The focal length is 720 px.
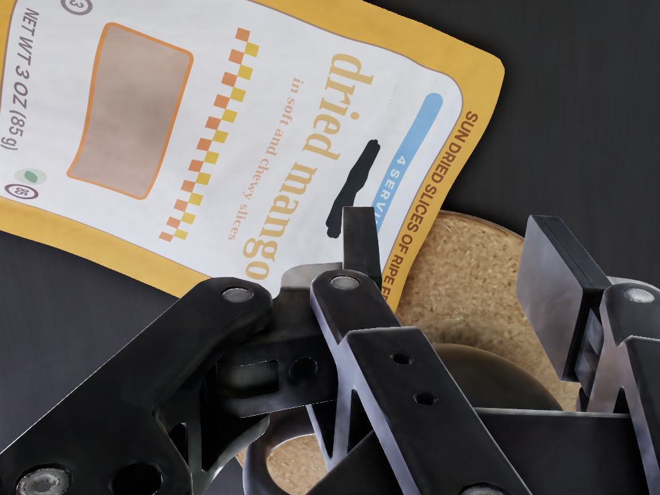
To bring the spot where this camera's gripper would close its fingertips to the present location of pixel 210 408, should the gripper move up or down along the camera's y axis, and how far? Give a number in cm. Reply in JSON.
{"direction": "down", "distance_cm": 2.9}

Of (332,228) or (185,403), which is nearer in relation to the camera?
(185,403)

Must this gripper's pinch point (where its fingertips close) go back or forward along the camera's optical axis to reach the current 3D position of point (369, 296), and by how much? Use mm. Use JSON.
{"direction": "back", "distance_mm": 52}

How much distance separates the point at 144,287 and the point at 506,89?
0.181 m

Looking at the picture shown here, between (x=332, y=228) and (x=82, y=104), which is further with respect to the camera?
(x=332, y=228)

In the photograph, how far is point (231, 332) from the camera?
111mm

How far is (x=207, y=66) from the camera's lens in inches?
10.18

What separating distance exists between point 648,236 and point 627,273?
0.064ft

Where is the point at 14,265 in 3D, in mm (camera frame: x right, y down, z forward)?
(-142, 8, 325)

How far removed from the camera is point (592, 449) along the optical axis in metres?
0.093

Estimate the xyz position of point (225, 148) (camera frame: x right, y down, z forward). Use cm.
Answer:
(-3.9, -3.7, 27.1)

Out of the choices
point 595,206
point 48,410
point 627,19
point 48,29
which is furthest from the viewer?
point 48,410

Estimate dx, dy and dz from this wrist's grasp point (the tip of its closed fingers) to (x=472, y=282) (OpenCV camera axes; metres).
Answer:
(0.035, 0.015, 0.145)

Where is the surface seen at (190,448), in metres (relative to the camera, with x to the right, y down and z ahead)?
(-0.020, 0.029, 0.106)

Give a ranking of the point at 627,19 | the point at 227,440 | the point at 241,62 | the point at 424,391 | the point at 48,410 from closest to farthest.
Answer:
1. the point at 424,391
2. the point at 227,440
3. the point at 241,62
4. the point at 627,19
5. the point at 48,410

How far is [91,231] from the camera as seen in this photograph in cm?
29.1

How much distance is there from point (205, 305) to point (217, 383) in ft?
0.055

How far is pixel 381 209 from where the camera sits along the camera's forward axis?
303 mm

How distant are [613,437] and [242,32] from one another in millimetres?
210

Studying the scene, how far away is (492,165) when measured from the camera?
30.8 centimetres

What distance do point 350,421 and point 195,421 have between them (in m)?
0.023

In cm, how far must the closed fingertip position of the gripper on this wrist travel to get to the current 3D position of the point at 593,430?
8.1

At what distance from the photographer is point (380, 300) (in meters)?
0.121

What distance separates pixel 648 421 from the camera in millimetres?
90

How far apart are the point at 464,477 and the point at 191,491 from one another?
0.030 meters

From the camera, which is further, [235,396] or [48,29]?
[48,29]

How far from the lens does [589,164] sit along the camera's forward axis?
1.011 feet
